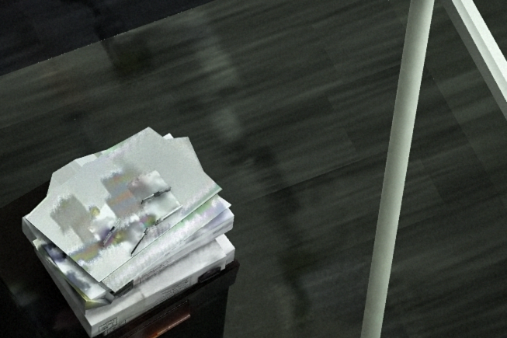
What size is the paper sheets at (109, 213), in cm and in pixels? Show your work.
True size ≈ 31.5 cm
Edges: (60, 250), (194, 150)
Apparent size = √((194 - 60)² + (250 - 150)²) = 167 px
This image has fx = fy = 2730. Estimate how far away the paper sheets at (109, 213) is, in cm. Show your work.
Depth = focal length × true size / apparent size = 2730 × 31.5 / 167 = 514.9 cm
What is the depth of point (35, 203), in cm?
506.7
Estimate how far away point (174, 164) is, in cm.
492.4
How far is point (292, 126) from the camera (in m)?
5.769
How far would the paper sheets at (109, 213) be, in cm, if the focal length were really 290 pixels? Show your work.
Depth = focal length × true size / apparent size = 290 × 31.5 / 167 = 54.7 cm
